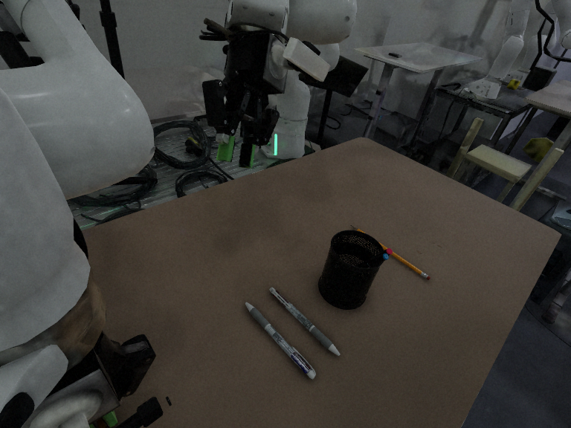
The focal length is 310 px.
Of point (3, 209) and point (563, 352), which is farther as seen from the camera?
point (563, 352)

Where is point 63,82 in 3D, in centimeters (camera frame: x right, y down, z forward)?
(-14.9, -8.8, 21.0)

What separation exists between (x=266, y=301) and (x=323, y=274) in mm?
100

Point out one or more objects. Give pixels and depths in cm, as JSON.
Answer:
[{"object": "black mesh pen holder", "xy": [355, 286], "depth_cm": 46.4}]

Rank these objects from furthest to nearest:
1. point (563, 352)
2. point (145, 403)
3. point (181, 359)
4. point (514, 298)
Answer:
point (563, 352)
point (514, 298)
point (181, 359)
point (145, 403)

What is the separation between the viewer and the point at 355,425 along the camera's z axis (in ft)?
1.219

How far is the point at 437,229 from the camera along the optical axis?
698mm

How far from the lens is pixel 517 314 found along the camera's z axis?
21.16 inches

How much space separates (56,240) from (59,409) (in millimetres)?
119

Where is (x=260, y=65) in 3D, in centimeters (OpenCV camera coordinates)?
(-3.3, -19.6, 41.0)

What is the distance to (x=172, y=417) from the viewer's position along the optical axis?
1.160ft

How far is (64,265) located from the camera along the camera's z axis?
17.8 centimetres

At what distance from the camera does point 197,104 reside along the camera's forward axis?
51.25 inches

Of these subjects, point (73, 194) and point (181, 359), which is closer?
point (73, 194)

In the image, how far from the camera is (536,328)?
1.647 metres

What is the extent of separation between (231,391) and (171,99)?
4.039 feet

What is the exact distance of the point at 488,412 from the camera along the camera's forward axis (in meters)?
1.278

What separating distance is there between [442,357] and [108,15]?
0.989 metres
